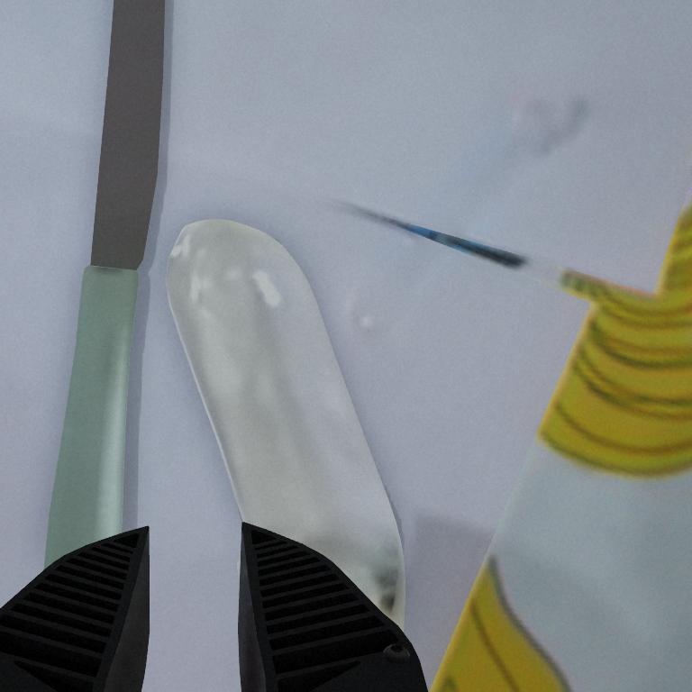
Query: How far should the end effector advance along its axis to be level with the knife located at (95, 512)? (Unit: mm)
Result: Roughly 83 mm.
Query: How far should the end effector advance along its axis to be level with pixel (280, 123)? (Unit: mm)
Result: Roughly 112 mm.
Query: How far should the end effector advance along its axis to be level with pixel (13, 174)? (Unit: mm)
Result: Roughly 105 mm.
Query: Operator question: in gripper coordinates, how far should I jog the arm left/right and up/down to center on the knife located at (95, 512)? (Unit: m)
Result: Left 0.029 m; down 0.027 m.
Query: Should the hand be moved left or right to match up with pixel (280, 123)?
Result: Right.
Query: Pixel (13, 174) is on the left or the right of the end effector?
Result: Left.
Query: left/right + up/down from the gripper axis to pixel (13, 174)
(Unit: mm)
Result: Left 50 mm; up 60 mm.
